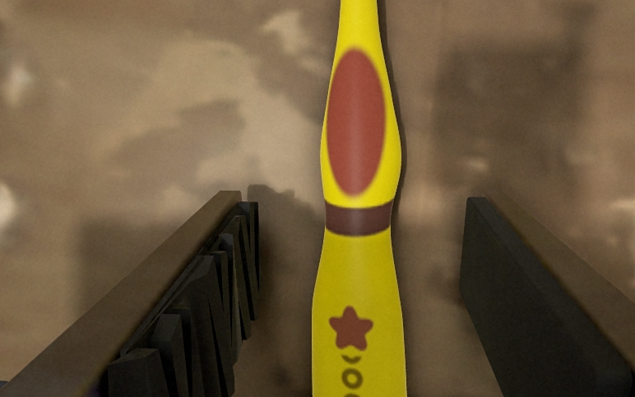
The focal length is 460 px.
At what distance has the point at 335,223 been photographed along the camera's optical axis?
3.28 inches

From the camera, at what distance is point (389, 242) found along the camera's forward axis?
0.274 ft

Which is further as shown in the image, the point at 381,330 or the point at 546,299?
the point at 381,330

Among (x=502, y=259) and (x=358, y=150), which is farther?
(x=358, y=150)

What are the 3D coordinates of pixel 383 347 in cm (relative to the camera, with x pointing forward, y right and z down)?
(8.2, 1.2, 2.7)

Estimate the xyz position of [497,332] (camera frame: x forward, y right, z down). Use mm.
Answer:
(61, 25, 19)

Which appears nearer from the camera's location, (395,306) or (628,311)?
(628,311)

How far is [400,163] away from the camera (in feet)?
0.275

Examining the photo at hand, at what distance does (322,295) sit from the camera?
3.36 inches

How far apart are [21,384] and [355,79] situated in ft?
0.204

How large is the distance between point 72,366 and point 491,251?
52mm

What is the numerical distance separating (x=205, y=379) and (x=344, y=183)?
0.040 metres

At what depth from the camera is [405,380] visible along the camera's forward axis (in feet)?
0.279

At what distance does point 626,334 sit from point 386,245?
4.7 cm

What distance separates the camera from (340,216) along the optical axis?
82 mm

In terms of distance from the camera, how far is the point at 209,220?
0.069m

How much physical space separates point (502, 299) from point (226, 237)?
3.8cm

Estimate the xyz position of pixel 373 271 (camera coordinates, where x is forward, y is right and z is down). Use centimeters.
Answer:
(8.1, 1.0, 1.3)

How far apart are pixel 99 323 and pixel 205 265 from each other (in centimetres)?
1.5

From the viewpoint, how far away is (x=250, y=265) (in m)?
0.076

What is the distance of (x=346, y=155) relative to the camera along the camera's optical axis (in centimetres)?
8.1
